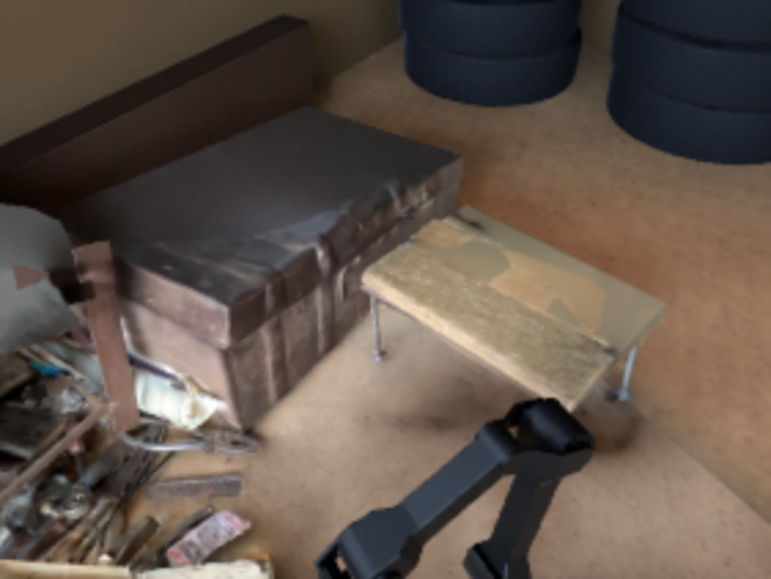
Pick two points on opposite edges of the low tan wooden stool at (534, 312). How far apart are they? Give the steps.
Real size ≈ 47.8 cm
Endpoints: (365, 269), (643, 340)
Apparent size = √((643 − 365)² + (340 − 269)²) = 287 px
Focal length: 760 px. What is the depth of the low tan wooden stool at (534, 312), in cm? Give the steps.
Depth = focal length × real size ÷ apparent size = 760 × 47.8 ÷ 287 = 126.6 cm
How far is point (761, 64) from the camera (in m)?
1.880
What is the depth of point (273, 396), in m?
1.405
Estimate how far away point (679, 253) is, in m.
1.755
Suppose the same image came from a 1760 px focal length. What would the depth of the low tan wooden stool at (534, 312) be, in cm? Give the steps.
Depth = focal length × real size ÷ apparent size = 1760 × 47.8 ÷ 287 = 293.1 cm
